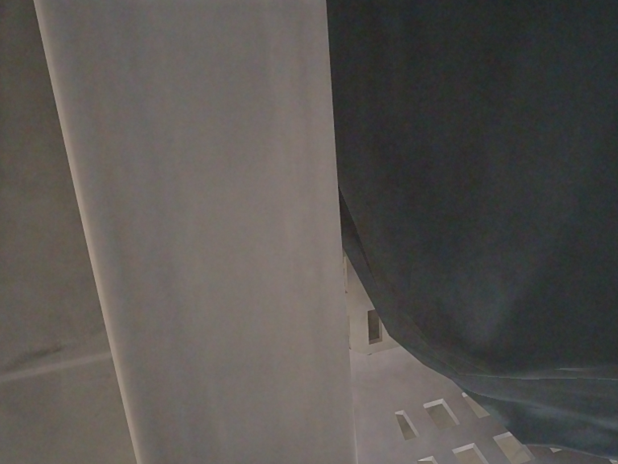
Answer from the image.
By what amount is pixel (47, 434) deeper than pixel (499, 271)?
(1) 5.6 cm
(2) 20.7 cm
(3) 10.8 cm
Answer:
3
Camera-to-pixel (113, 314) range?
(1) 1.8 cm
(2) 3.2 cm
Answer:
2
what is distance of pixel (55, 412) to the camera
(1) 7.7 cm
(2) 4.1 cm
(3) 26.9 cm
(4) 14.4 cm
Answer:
4
